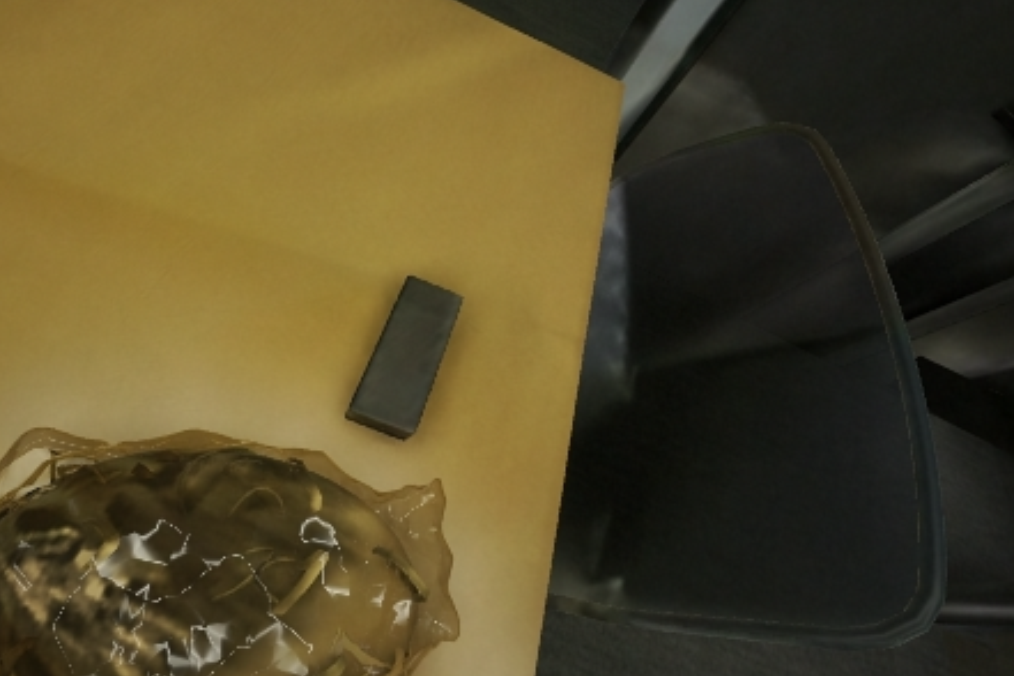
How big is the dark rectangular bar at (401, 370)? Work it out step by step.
Real span ≈ 12.8 cm
Edges: (377, 431), (435, 285)
Span in the image = √((435 - 377)² + (431 - 285)²) = 157 px
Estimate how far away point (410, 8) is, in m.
0.647
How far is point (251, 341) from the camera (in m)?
0.384
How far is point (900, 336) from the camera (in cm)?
35.7
